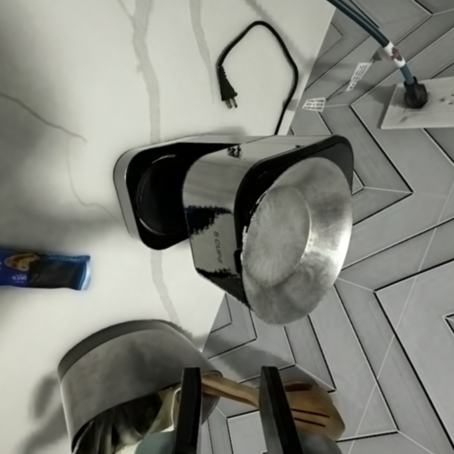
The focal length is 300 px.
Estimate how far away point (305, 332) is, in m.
0.480
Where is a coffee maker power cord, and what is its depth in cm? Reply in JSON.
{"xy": [230, 92], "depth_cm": 47.9}
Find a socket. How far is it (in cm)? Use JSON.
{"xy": [447, 108], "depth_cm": 42.1}
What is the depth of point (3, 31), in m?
0.309
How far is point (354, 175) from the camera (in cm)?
49.6
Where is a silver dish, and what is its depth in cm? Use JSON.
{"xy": [314, 197], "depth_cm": 26.5}
